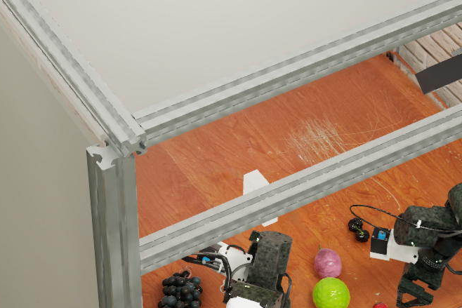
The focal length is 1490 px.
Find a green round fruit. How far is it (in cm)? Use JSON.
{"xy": [337, 299], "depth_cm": 283.1}
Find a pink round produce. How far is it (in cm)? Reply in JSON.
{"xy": [326, 263], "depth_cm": 290.7}
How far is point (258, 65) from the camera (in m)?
1.64
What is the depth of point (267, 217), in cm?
177.8
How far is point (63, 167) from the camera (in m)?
1.74
